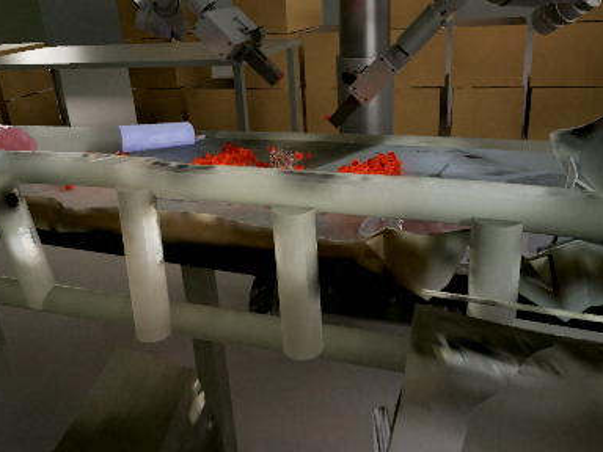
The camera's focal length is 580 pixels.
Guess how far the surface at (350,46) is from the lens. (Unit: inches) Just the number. 60
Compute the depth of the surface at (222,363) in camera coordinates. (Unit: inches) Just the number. 39
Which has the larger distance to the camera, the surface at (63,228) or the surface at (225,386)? surface at (225,386)
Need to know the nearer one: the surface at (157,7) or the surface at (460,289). surface at (460,289)
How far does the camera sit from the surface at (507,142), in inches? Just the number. 45
